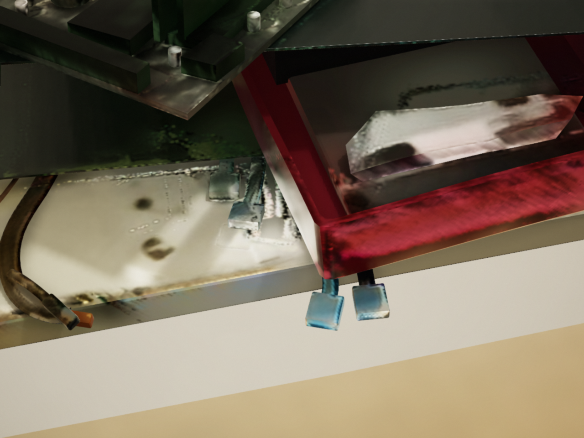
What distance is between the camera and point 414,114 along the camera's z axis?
643 millimetres

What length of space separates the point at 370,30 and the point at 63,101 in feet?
0.642

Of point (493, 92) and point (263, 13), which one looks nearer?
point (263, 13)

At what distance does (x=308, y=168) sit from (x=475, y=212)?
91mm

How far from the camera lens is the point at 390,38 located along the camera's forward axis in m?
0.610

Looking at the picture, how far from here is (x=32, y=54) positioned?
584 millimetres

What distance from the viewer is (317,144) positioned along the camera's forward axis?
0.655m

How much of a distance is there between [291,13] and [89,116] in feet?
0.501

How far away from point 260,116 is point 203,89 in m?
0.080

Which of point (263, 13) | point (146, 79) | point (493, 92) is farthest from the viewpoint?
point (493, 92)

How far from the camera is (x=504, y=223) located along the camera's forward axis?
0.632 metres

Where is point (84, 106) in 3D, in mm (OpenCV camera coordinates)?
(-114, -62, 715)

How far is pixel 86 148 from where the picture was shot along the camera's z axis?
27.29 inches

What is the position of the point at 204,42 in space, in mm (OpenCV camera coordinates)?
(-39, -79, 578)

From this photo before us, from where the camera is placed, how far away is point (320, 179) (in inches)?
25.64

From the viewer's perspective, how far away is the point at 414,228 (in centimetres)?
61.1

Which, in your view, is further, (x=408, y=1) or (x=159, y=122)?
(x=159, y=122)
